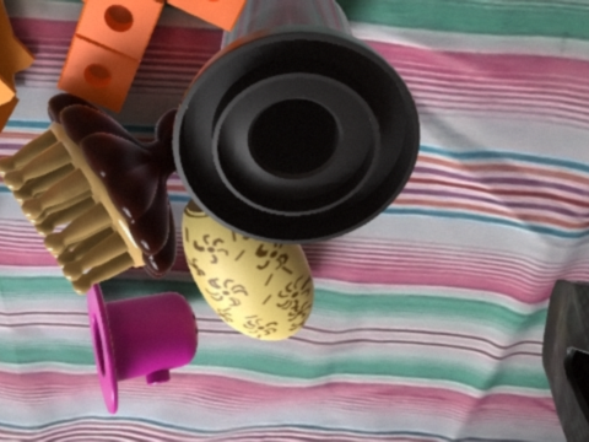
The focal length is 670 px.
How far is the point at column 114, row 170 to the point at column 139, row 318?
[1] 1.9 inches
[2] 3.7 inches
[2]

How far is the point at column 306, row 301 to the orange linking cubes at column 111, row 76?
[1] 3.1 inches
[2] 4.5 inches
[2]

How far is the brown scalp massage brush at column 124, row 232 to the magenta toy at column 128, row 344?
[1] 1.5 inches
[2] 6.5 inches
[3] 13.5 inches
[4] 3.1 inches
[4]

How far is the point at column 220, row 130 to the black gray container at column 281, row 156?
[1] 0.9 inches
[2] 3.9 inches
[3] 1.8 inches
[1]

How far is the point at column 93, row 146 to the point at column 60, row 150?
0.6 inches

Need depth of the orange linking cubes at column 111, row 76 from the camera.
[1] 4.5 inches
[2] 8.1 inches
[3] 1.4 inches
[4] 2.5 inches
[2]

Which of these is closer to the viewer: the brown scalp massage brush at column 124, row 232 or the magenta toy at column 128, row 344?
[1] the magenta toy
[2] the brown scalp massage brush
[2]

